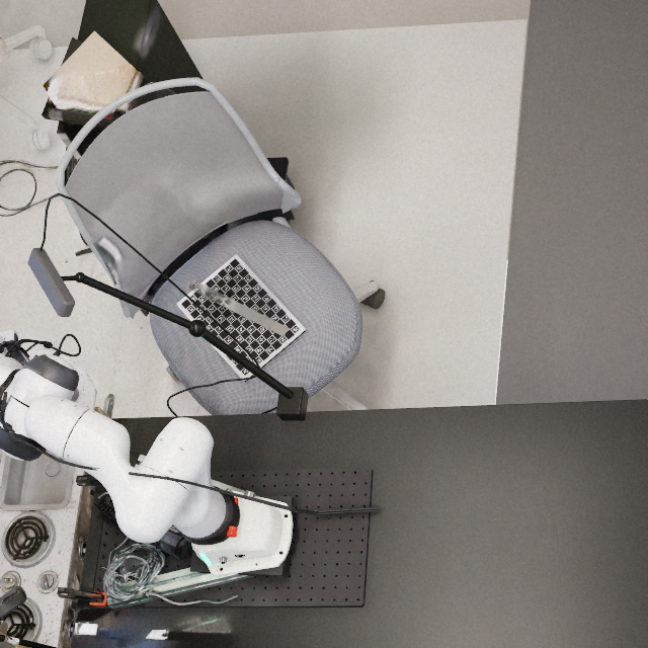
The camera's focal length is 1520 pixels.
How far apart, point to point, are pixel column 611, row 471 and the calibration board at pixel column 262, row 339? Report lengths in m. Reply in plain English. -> roughly 1.01 m
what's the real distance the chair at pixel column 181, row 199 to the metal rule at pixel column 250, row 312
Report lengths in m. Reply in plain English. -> Around 0.33 m, point to point.
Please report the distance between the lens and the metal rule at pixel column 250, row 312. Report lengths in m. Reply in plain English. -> Looks like 3.77 m.
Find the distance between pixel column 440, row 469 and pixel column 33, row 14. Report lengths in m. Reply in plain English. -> Around 2.59 m, point to point.
